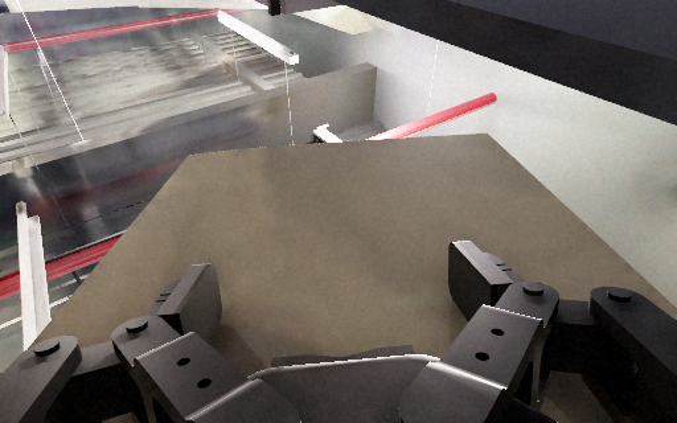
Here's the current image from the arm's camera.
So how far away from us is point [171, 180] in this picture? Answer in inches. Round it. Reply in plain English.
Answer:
The estimated depth of point [171, 180] from the camera is 10 inches.
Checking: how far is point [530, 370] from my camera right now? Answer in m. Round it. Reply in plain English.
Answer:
Point [530, 370] has a depth from the camera of 0.08 metres.
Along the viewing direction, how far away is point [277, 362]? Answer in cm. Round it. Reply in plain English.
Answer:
Measured from the camera, point [277, 362] is 9 centimetres away.
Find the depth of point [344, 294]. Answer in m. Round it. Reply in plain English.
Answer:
Point [344, 294] lies at roughly 0.15 metres from the camera.
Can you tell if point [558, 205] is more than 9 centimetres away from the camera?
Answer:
yes
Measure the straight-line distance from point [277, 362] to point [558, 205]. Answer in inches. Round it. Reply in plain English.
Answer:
A string stretched from point [277, 362] to point [558, 205] would measure 7 inches.
